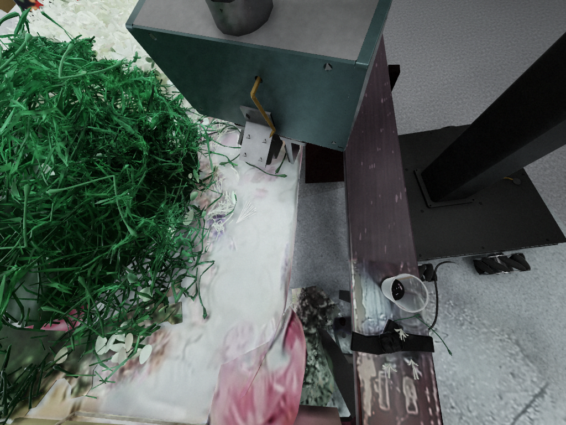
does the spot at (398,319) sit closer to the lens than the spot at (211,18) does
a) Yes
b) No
b
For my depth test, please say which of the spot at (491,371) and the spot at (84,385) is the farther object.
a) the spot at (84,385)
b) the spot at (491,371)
b
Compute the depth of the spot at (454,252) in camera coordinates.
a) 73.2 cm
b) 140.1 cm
a
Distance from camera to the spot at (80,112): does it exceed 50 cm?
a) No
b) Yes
a
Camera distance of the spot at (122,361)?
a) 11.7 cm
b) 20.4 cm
b
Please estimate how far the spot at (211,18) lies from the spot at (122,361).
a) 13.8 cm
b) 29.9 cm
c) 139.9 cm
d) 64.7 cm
b
